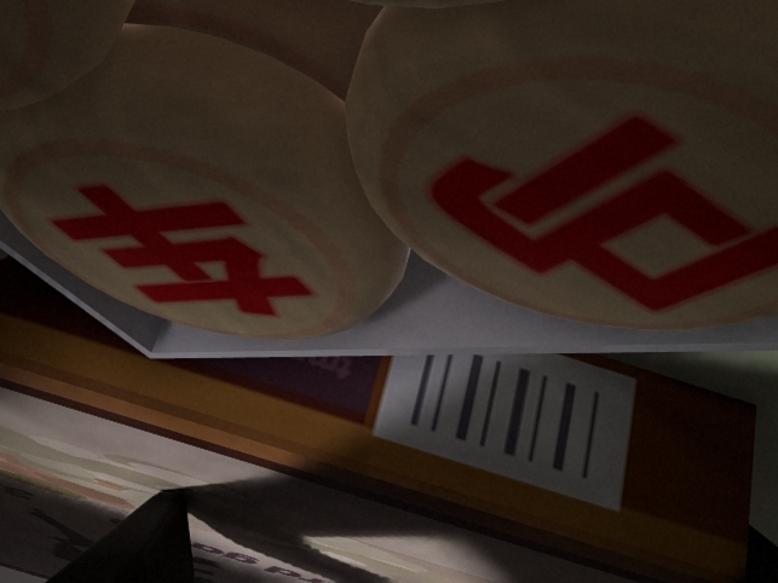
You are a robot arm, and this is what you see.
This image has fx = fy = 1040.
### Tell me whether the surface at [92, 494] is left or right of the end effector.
Confirmed: left.

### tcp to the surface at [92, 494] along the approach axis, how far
Still 6 mm.

